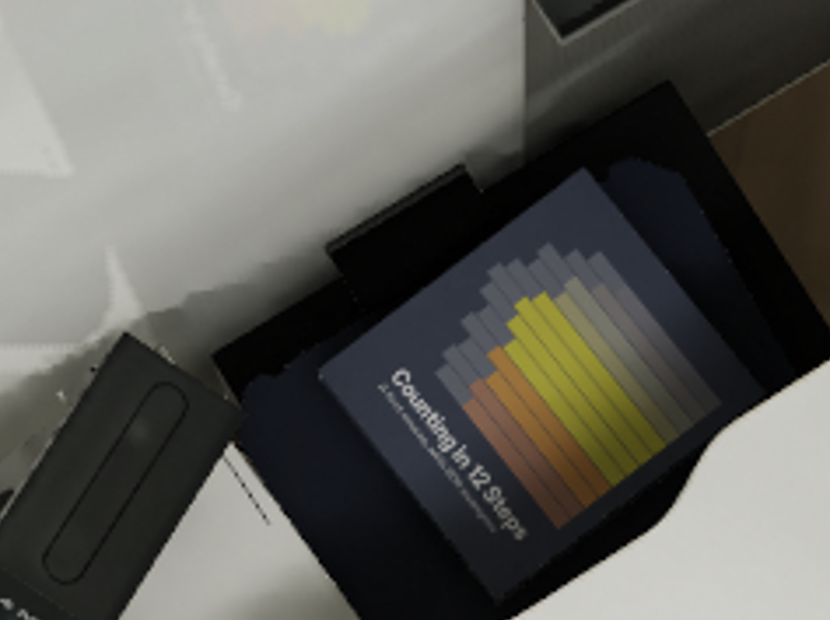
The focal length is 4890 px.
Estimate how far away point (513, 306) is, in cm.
340.3
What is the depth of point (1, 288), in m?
3.027
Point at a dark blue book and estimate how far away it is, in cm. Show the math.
Location: (590, 394)
Opposite edges: (406, 489), (675, 282)
Apparent size = √((675 - 406)² + (489 - 282)²) = 339 px
Real size ≈ 23.6 cm
Depth = focal length · real size / apparent size = 4890 · 23.6 / 339 = 340.4 cm
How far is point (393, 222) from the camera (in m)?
3.461
